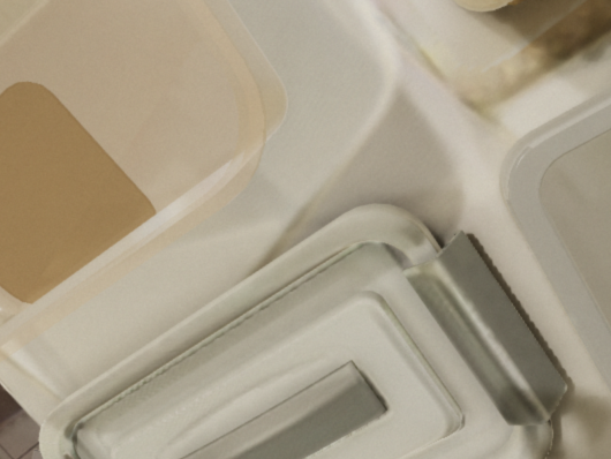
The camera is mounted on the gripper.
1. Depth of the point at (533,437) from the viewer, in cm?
The camera is 27 centimeters from the point at (533,437).
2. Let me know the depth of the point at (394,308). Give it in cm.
That's 27 centimeters.
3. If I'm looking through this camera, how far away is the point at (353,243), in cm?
Around 26 centimeters.
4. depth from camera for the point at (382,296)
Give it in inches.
About 11 inches.
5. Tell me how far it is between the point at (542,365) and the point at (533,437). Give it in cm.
4 centimeters or so.
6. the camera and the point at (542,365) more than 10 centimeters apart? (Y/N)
Y.
